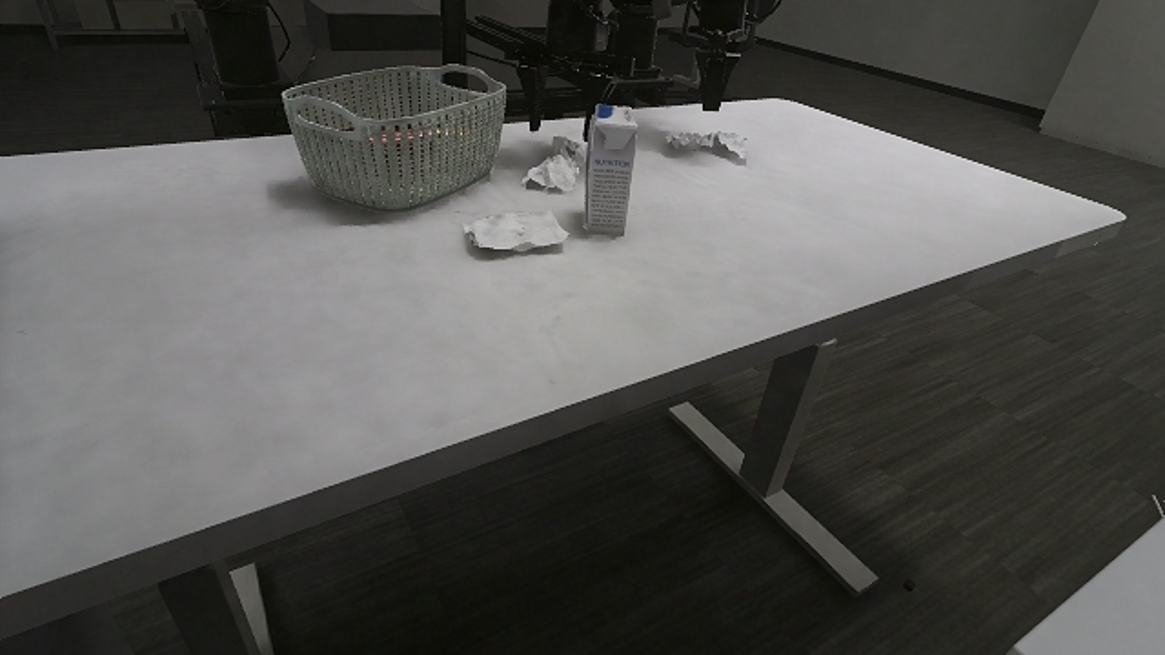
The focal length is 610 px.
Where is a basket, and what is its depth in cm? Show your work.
Pixel: (323, 155)
Endpoints: (300, 154), (502, 123)
Apparent span = sqrt((502 - 300)^2 + (154 - 123)^2) = 204 px
Actual span: about 20.5 cm
Distance from the camera = focal length * actual span / apparent span = 610 * 20.5 / 204 = 61.3 cm
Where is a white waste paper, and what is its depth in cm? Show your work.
Pixel: (519, 222)
Endpoints: (471, 240), (558, 223)
Apparent span = sqrt((558 - 471)^2 + (240 - 223)^2) = 89 px
Actual span: about 8.6 cm
Distance from the camera = focal length * actual span / apparent span = 610 * 8.6 / 89 = 58.9 cm
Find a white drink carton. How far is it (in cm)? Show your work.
Pixel: (616, 137)
Endpoints: (603, 234), (614, 105)
Apparent span = sqrt((614 - 603)^2 + (234 - 105)^2) = 129 px
Actual span: about 12.0 cm
Distance from the camera = focal length * actual span / apparent span = 610 * 12.0 / 129 = 56.7 cm
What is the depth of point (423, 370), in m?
0.40
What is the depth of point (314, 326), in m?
0.43
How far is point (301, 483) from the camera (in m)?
0.32
